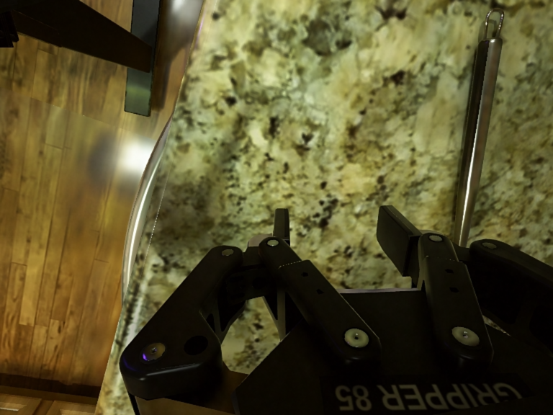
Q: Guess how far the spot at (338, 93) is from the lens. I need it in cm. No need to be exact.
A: 23 centimetres
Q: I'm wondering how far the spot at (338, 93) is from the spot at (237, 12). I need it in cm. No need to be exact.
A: 9 centimetres
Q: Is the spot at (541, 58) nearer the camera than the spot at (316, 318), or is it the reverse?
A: the spot at (316, 318)
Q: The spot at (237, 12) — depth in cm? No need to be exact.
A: 20 centimetres
